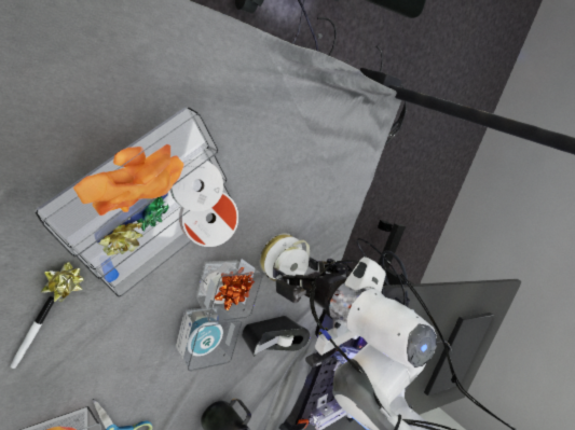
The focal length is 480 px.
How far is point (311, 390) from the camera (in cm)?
131.9
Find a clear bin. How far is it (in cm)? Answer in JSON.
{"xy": [216, 268], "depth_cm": 88.4}
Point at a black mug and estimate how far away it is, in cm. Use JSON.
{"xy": [226, 419], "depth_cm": 105.2}
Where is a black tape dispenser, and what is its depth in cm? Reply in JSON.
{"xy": [259, 338], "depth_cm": 101.7}
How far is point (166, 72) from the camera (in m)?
0.725
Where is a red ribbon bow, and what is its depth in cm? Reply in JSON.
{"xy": [230, 282], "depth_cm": 88.3}
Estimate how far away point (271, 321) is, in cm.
109.4
